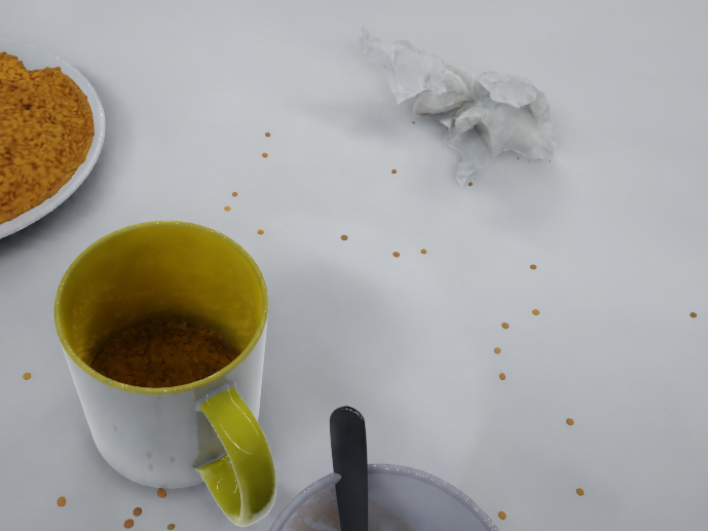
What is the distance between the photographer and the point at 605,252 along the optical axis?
45.8cm

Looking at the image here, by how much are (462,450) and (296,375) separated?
9.4 cm

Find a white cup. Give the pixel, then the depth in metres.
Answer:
(170, 419), 0.272 metres

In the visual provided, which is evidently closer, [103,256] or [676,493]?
[103,256]

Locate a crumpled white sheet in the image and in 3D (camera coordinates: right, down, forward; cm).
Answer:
(472, 99), at (8.3, -11.7, 50.2)

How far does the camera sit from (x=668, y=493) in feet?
1.20

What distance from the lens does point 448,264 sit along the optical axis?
17.12 inches

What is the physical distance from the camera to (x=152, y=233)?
0.30 m

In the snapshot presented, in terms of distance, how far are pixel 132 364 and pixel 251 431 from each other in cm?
9.5

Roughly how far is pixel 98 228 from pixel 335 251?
0.14 metres

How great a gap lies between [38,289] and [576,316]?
0.31m

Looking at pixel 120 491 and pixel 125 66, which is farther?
pixel 125 66

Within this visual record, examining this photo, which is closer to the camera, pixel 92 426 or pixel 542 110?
pixel 92 426

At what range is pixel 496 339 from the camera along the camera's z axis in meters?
0.41

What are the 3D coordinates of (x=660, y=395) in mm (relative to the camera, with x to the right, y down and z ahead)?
(170, 73, 399)

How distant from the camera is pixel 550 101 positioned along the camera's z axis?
54.4 cm

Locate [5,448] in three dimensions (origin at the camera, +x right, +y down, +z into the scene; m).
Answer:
(-0.163, 0.086, 0.333)

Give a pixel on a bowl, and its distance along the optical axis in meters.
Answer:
(17, 49), 0.473 meters

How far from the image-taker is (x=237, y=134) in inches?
18.82

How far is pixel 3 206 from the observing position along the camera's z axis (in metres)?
0.40
